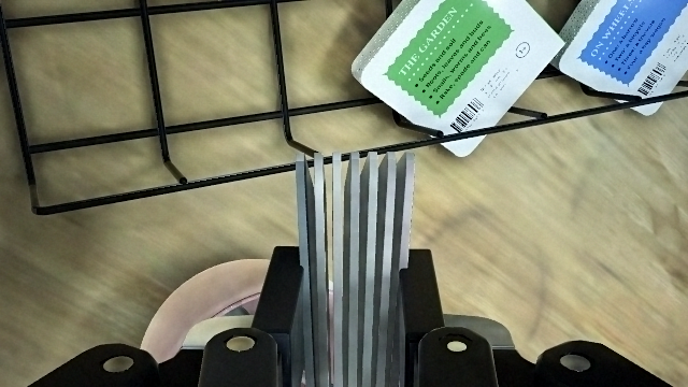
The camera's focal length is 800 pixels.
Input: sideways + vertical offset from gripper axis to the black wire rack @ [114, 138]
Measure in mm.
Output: 117 millimetres to the left / 32 millimetres down
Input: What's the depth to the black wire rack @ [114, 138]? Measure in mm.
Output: 398 millimetres
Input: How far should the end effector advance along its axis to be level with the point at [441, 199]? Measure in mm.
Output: 296 millimetres
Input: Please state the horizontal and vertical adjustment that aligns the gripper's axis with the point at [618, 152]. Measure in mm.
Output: 182 millimetres to the right / 78 millimetres down
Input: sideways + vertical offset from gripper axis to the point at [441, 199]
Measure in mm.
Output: 58 millimetres to the right / 91 millimetres down
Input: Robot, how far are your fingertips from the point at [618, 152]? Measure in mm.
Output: 403 millimetres
